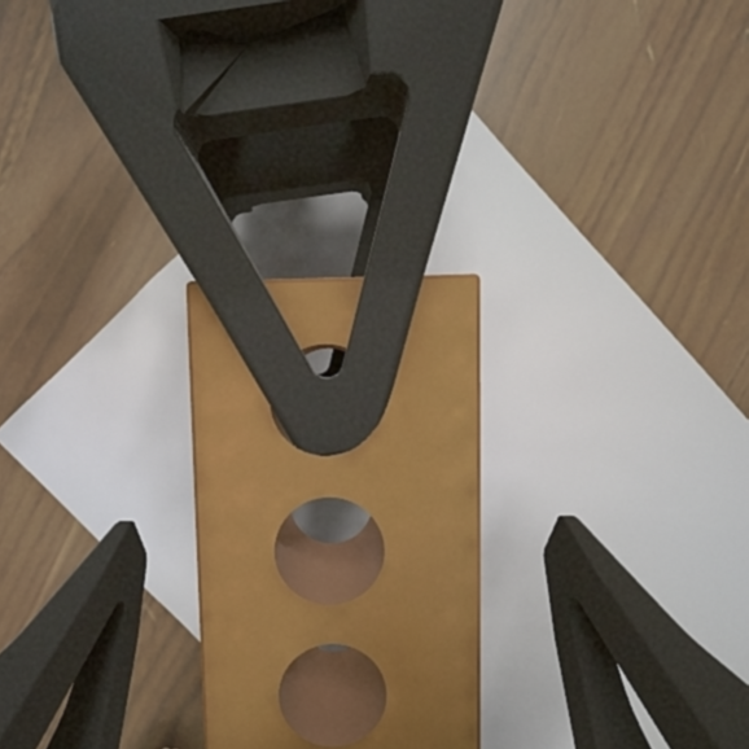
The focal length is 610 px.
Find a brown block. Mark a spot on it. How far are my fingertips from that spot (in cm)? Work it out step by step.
Where the fingertips would meet: at (343, 536), depth ≈ 12.5 cm
Brown block: at (358, 708), depth ≈ 12.8 cm
Forward = object depth - fingertip depth = 12.8 - 12.5 = 0.3 cm
Right of the fingertips ≈ 0.3 cm
Down from the fingertips ≈ 3.6 cm
Total distance = √(forward² + right² + down²) = √(0.3² + 0.3² + 3.6²) = 3.6 cm
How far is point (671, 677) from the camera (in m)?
0.082
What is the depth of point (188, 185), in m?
0.097
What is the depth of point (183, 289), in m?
0.231
